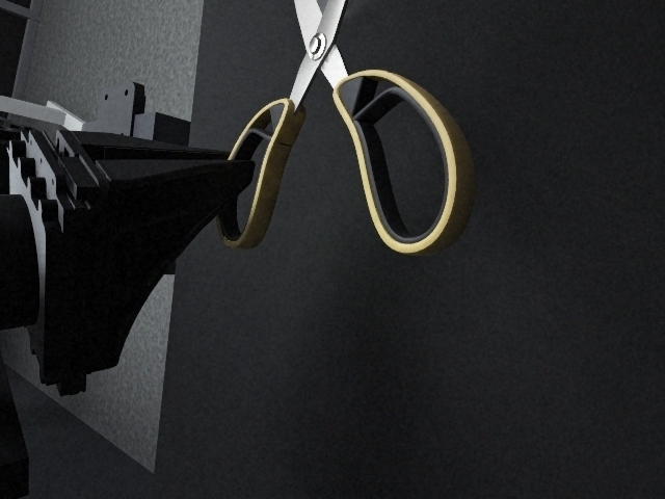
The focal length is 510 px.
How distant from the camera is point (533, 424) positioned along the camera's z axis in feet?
0.70

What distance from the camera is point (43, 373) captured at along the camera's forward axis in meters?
0.21

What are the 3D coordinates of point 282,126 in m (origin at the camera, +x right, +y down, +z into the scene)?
(-0.022, -0.054, 0.225)

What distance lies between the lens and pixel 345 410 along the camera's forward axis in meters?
0.28

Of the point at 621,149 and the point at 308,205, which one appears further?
the point at 308,205

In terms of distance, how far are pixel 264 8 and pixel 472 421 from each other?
0.950ft

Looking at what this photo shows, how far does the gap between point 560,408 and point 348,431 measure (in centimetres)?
11.5

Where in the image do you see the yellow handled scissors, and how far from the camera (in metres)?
(354, 95), 0.192 metres

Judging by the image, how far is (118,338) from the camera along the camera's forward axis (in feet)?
0.79

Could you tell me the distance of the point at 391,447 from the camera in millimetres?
260

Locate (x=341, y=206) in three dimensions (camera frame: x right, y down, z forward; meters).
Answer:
(0.005, -0.025, 0.291)

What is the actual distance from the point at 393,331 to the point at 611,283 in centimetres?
10.5

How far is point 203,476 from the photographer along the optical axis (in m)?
0.36

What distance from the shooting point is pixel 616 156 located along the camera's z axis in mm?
200

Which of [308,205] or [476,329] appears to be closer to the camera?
[476,329]

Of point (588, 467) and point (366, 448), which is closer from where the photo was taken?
point (588, 467)

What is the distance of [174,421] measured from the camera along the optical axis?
0.39 m

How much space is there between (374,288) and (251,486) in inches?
6.27
